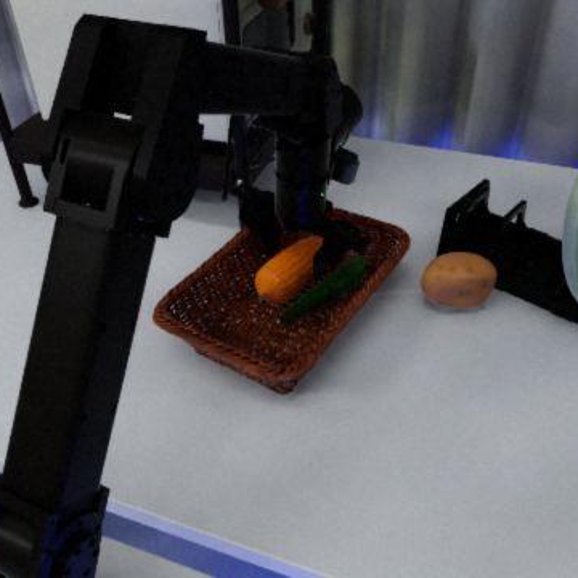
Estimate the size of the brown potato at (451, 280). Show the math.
True size ~ 8.8 cm
Edges: (420, 280), (496, 280)
Size in pixels = 496 - 420 = 76 px
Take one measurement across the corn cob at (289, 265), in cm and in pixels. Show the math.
True size ~ 4.9 cm
Edges: (277, 253), (306, 282)
Size in pixels = sqrt((306 - 277)**2 + (282 - 253)**2) = 41 px
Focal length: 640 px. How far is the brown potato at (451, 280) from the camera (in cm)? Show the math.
Depth = focal length * true size / size in pixels = 640 * 8.8 / 76 = 74.1 cm
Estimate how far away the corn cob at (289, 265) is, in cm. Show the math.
Depth = focal length * true size / size in pixels = 640 * 4.9 / 41 = 76.5 cm
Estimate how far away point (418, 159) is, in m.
1.065
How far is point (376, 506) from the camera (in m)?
0.567
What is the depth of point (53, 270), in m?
0.406
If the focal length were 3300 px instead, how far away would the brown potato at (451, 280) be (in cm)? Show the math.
Depth = focal length * true size / size in pixels = 3300 * 8.8 / 76 = 382.1 cm
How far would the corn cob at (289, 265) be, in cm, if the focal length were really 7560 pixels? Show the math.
Depth = focal length * true size / size in pixels = 7560 * 4.9 / 41 = 903.5 cm
